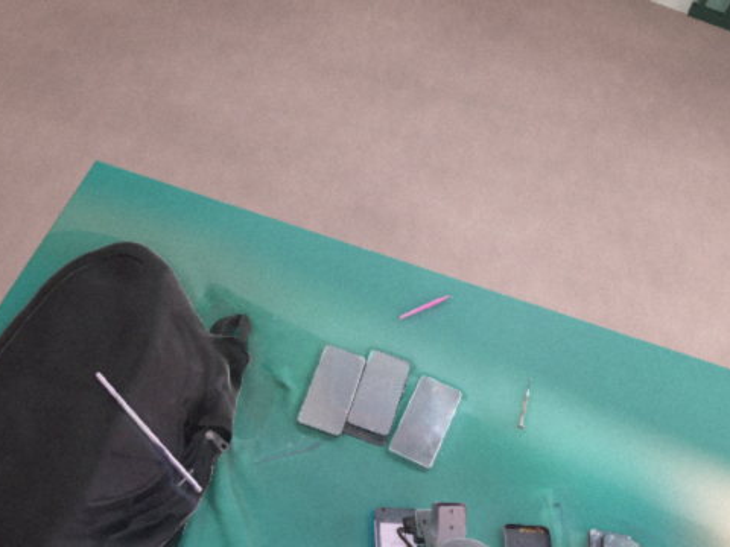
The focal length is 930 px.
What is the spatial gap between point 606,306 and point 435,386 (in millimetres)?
1370

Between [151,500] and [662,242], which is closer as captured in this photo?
[151,500]

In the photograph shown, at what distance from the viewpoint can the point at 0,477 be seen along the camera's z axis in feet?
4.348

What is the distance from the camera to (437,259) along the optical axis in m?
2.826

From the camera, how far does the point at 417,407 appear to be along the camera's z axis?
5.155ft

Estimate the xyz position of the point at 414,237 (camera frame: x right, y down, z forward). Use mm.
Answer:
(152, -110, 2862)

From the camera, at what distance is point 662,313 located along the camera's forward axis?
284.7 cm

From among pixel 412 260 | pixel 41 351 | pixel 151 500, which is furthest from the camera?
pixel 412 260

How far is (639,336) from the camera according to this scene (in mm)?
2779

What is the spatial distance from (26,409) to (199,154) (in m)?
1.631

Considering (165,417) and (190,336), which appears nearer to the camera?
(165,417)

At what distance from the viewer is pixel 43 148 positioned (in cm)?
282.5

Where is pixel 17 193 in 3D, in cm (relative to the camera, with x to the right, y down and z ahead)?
(-101.8, -23.4, 270.4)

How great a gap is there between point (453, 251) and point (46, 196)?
1.228 metres

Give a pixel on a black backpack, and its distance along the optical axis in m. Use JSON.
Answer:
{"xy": [66, 459], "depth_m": 1.354}

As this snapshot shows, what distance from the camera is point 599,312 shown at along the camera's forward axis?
2809mm

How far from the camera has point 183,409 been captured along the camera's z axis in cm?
143.6

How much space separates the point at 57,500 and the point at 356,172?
6.023ft

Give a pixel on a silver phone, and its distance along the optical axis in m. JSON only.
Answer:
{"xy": [438, 406], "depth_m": 1.580}
